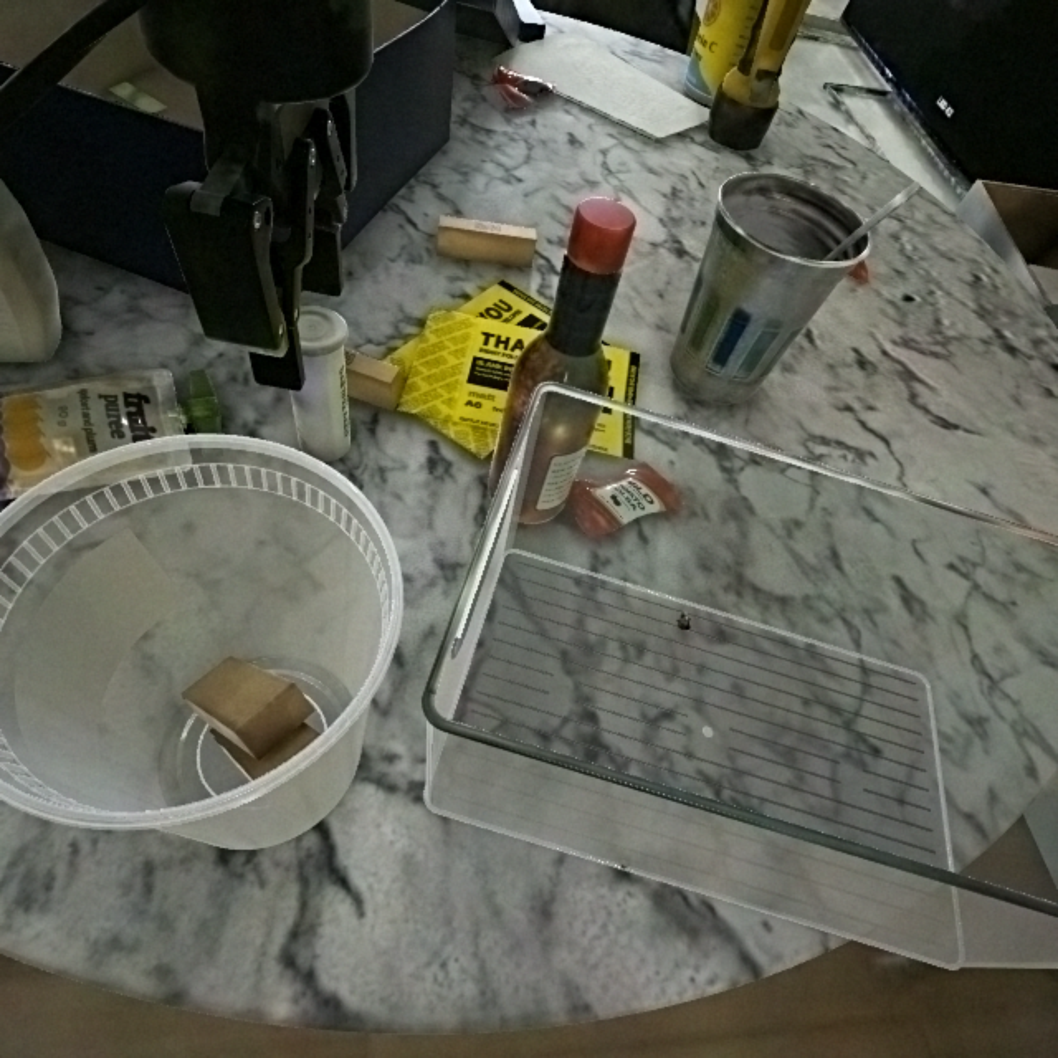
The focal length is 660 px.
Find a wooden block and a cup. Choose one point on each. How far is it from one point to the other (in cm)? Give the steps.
Wooden block: at (386, 392), depth ≈ 40.3 cm
Cup: at (764, 258), depth ≈ 37.2 cm
Difference across the image ≈ 22.9 cm
Depth difference = 40.3 - 37.2 = 3.1 cm
Total distance = √(difference across the image² + depth difference²) = √(22.9² + 3.1²) = 23.1 cm
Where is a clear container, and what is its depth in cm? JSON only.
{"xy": [802, 703], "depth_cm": 34.7}
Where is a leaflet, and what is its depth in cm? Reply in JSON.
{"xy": [495, 303], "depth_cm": 49.4}
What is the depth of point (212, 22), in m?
0.191
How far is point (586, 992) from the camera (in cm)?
26.2
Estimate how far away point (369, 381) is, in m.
0.399
